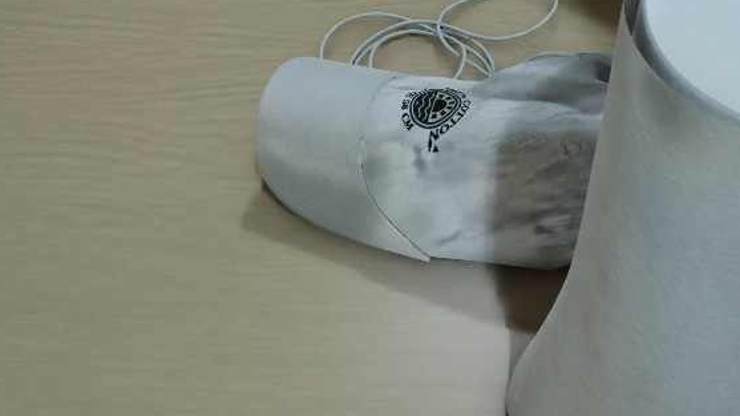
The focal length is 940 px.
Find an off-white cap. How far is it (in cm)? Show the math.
Pixel: (359, 122)
Edges: (433, 77), (433, 256)
Size in the image = 256 - 77 = 179 px
Actual size: about 11.8 cm
Depth = focal length * actual size / size in the image = 940 * 11.8 / 179 = 62.0 cm
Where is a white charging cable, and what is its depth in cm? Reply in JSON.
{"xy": [490, 67], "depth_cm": 71.6}
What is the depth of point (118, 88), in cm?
72.8
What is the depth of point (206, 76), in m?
0.732
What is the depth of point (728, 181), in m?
0.281
